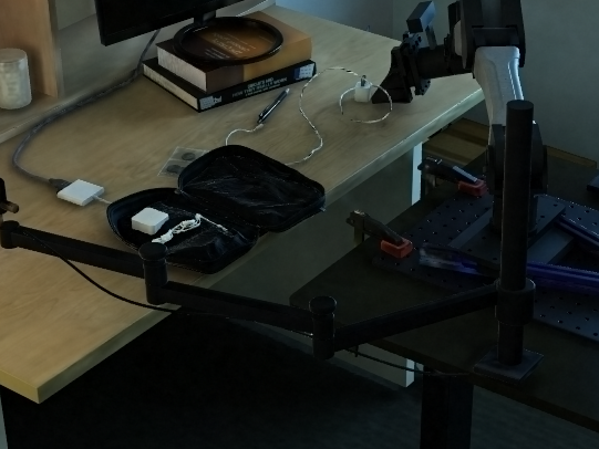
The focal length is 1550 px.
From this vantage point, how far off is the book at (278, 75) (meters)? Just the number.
2.83
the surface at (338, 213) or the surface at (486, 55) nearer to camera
surface at (486, 55)
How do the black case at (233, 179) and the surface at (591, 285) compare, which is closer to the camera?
surface at (591, 285)
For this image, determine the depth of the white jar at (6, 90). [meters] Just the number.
2.71
